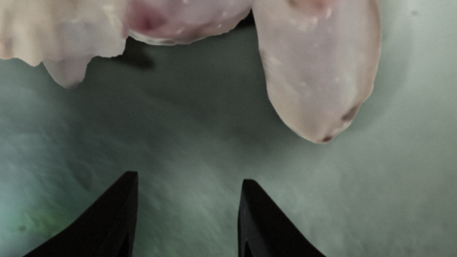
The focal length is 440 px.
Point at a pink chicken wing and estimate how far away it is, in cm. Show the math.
Position in the image: (324, 32)
Opposite edges: (262, 62), (378, 61)
Span in the image = sqrt((378 - 262)^2 + (62 - 61)^2) = 116 px
Actual span: about 4.7 cm
Distance from the camera = focal length * actual span / span in the image = 440 * 4.7 / 116 = 17.8 cm
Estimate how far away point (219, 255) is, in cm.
25.3
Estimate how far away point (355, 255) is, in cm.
23.2
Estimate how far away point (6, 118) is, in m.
0.26
